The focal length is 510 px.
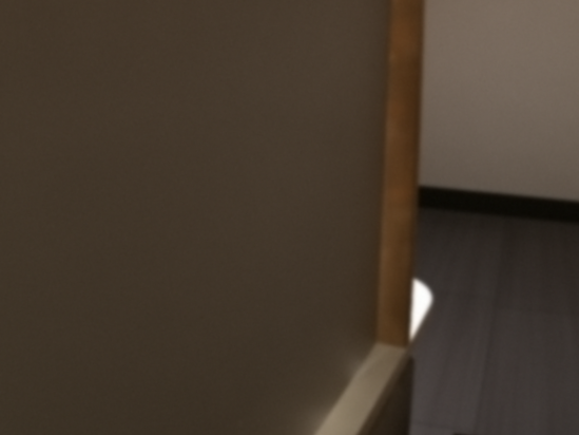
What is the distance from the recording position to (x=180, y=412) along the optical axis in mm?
158

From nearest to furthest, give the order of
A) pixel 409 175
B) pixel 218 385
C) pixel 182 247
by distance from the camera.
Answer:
pixel 182 247 < pixel 218 385 < pixel 409 175

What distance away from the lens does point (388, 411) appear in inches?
11.94

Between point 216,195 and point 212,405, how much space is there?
7.4 cm

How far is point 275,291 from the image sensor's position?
20.5 cm

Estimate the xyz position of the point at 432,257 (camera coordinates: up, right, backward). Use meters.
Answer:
(-0.144, 0.506, -1.771)

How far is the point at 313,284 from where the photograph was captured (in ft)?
0.779

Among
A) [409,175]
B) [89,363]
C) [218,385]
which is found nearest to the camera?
[89,363]

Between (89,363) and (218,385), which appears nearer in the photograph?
(89,363)

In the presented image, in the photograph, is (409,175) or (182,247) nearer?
(182,247)

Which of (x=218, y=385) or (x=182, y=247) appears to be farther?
(x=218, y=385)

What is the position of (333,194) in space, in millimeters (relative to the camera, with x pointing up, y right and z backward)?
(11, 21, -242)

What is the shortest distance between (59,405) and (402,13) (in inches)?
9.98

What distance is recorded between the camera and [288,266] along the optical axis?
0.212 metres

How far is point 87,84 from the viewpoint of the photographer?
0.358ft

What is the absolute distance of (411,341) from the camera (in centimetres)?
34.9

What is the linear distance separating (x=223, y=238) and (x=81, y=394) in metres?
0.069

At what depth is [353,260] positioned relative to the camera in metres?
0.281

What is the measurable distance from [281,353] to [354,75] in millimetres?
134

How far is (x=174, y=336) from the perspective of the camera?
0.152m

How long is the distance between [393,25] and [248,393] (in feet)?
0.683

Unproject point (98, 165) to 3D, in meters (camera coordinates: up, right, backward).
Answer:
(0.012, -0.046, -0.117)

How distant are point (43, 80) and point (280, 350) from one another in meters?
0.152
